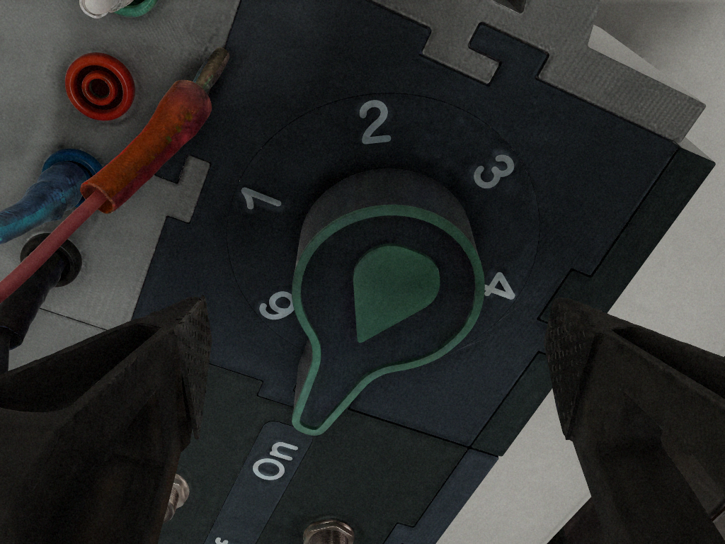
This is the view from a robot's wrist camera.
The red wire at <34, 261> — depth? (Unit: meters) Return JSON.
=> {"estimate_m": 0.112}
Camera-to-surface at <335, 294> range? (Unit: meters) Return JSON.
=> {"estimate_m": 0.158}
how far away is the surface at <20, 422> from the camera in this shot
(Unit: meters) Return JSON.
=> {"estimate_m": 0.085}
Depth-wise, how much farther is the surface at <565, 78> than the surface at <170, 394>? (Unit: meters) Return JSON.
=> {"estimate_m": 0.030}
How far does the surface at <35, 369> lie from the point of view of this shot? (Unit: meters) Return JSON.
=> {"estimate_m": 0.103}
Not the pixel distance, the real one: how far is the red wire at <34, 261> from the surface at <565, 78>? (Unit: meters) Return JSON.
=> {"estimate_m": 0.110}
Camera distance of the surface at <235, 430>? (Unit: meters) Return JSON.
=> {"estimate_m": 0.204}
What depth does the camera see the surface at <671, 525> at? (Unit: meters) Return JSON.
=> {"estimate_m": 0.119}
